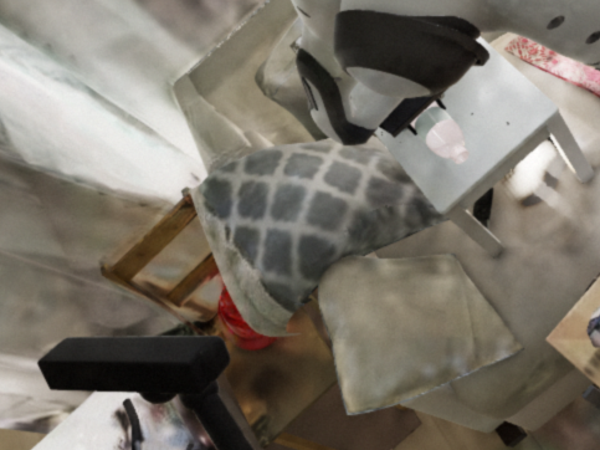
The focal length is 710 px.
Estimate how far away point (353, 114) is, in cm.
88.7
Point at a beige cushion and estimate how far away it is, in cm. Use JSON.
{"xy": [380, 344], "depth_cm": 123.9}
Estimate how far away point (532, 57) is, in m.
1.477
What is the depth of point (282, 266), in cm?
133.7
